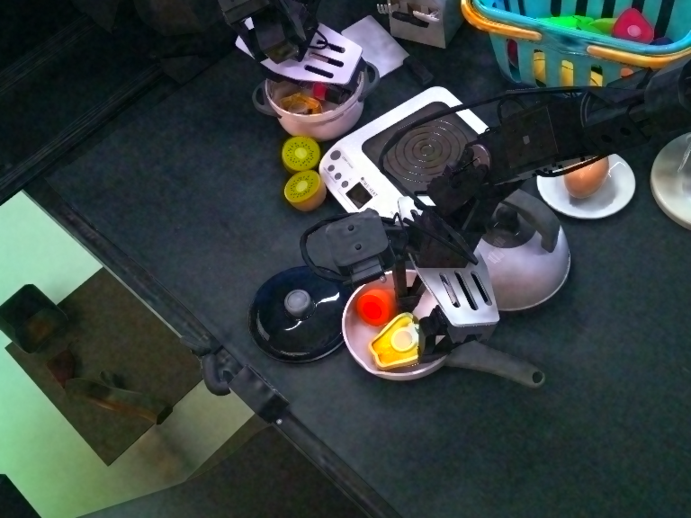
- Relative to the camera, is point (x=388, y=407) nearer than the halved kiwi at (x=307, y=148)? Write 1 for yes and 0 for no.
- 1
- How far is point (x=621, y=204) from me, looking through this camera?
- About 85.2 cm.
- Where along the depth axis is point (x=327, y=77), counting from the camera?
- About 89.5 cm.
